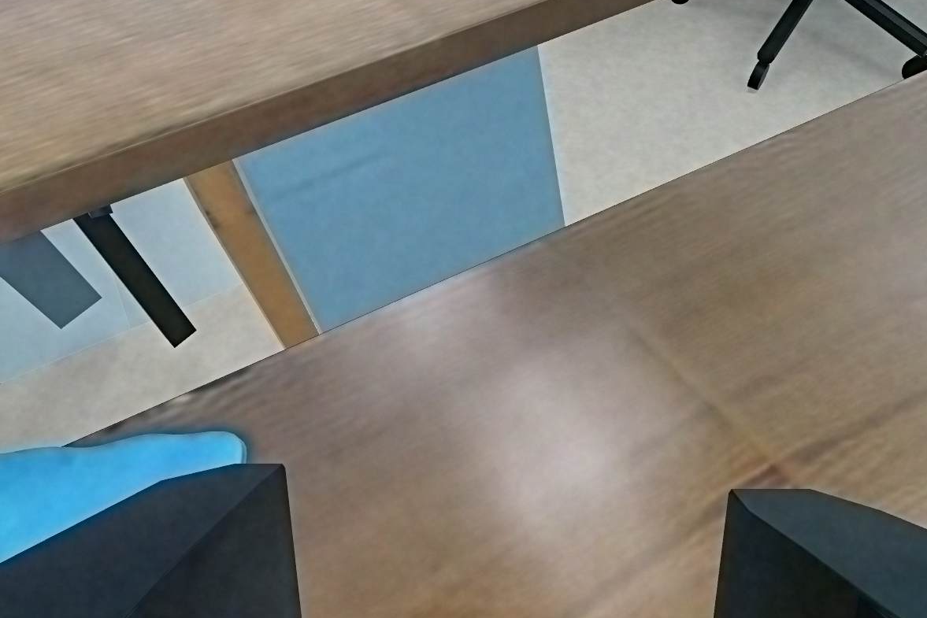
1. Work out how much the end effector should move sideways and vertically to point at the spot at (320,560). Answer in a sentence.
The planar move that aligns the end effector with the spot at (320,560) is 66 millimetres left and 82 millimetres down.
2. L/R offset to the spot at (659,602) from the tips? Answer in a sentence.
To be in line with the spot at (659,602), the fingertips should slide 53 millimetres right.
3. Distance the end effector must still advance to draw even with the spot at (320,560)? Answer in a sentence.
The forward offset of the spot at (320,560) from the gripper's fingertips along the gripper's pointing direction is 131 millimetres.
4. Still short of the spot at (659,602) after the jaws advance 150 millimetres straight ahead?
Nope
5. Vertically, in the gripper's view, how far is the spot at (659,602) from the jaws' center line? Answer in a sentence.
In the end effector frame, the vertical misalignment between the approach axis and the spot at (659,602) is 91 millimetres down.
